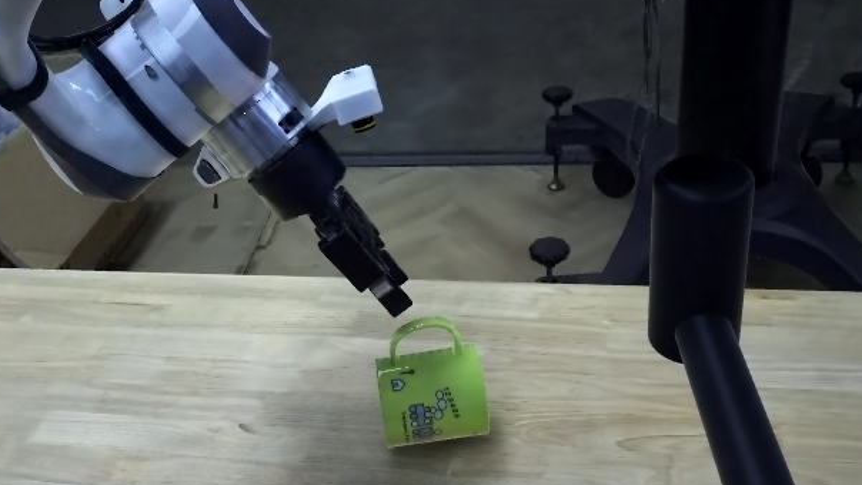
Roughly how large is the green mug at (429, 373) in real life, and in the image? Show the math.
Actual span ≈ 11.5 cm
Edge pixels: (421, 318), (439, 440)
Apparent span = √((439 - 421)² + (440 - 318)²) = 123 px
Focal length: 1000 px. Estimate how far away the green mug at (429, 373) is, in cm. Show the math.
Depth = focal length · actual span / apparent span = 1000 · 11.5 / 123 = 93.5 cm
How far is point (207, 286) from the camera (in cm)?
123.9
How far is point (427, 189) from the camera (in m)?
2.855
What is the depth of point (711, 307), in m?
0.336
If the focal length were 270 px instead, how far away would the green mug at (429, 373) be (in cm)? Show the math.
Depth = focal length · actual span / apparent span = 270 · 11.5 / 123 = 25.2 cm
